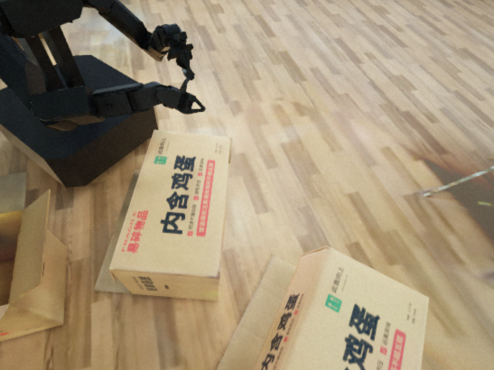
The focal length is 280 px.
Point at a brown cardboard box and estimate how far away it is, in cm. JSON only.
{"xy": [184, 216], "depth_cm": 96.4}
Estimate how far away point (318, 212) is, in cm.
137.6
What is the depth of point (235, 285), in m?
1.143
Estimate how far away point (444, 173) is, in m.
1.593
